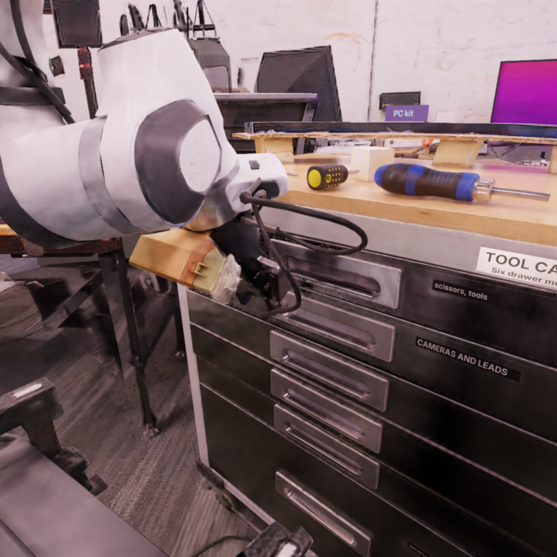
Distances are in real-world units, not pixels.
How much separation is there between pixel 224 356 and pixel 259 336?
0.121 m

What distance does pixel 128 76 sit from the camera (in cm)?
28.6

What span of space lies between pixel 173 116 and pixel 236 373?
0.523m

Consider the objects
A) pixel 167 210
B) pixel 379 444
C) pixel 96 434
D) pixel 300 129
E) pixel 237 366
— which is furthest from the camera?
pixel 96 434

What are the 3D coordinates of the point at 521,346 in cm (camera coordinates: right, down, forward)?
(23.8, 6.7, 37.5)

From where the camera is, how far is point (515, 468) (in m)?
0.415

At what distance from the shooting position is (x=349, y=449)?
57.7cm

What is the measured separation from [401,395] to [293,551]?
34.1 centimetres

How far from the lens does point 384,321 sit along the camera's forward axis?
0.471m

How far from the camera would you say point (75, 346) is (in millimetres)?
1774

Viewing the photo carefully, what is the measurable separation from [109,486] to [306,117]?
117.3 cm

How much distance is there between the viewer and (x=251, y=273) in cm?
48.1

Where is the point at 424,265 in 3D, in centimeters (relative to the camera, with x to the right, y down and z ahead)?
(15.7, -1.4, 41.4)

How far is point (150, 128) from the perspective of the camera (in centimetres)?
26.8

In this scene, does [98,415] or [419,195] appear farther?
[98,415]

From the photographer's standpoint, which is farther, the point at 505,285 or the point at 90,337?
the point at 90,337

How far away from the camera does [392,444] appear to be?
51.7 centimetres
